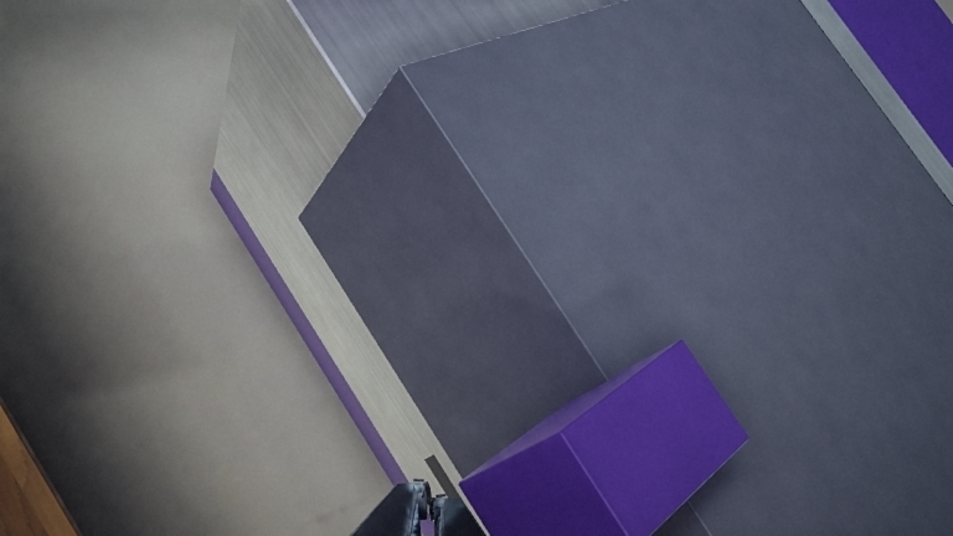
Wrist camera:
The gripper, to aim squarely at the spot at pixel (583, 183), must move in the image up.
The forward distance from the fingertips along the gripper's axis to the spot at pixel (583, 183) is 17 millimetres.
The separation between the fingertips and the spot at pixel (21, 321) measures 102 millimetres.
The lateral shift required before the jaws line up with the spot at pixel (583, 183) is 19 millimetres to the right.
Distance from the claw tips to the spot at pixel (66, 384) is estimated at 92 millimetres.
